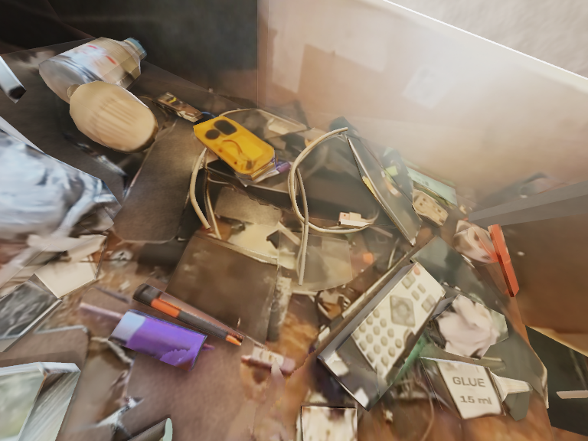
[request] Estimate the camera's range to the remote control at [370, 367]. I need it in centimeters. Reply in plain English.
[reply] Measured from the camera, the remote control at [370, 367] is 13.9 cm away.
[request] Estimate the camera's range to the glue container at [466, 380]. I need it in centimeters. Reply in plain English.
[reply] Measured from the camera, the glue container at [466, 380] is 14.9 cm away.
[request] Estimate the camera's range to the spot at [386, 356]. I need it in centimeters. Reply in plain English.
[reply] Measured from the camera, the spot at [386, 356] is 14.5 cm away.
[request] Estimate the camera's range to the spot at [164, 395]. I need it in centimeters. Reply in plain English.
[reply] Measured from the camera, the spot at [164, 395] is 12.7 cm away.
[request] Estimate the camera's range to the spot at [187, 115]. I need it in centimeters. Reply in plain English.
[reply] Measured from the camera, the spot at [187, 115] is 27.8 cm away.
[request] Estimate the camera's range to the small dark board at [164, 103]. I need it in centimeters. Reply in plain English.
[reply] Measured from the camera, the small dark board at [164, 103] is 28.2 cm away.
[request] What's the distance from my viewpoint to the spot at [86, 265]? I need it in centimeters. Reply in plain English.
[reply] By my estimate, the spot at [86, 265] is 15.4 cm from the camera.
